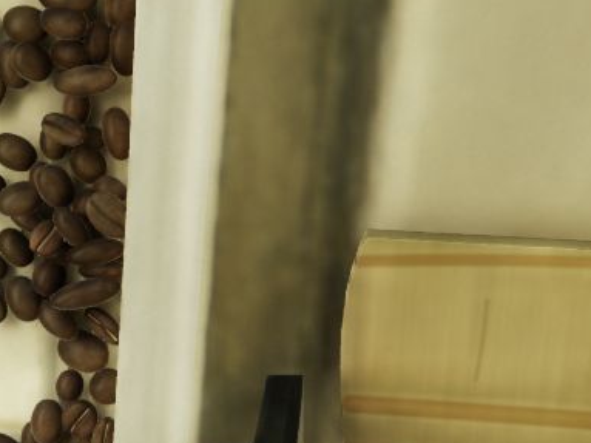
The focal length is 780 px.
Please tell me the depth of the surface at (84, 423) as seen from the camera. A rough figure will do. Around 19 cm.
Please tell me the depth of the surface at (292, 306) as seen from the camera. A rough figure will do. Around 17 cm.
How far laterally do the gripper fingers have to travel to be aligned with the surface at (292, 306)? A rough figure will do. 4 cm to the left.
which direction should the robot hand go, and how much, to face the surface at (84, 423) straight on
A rough figure will do. 9 cm to the left; 1 cm down.
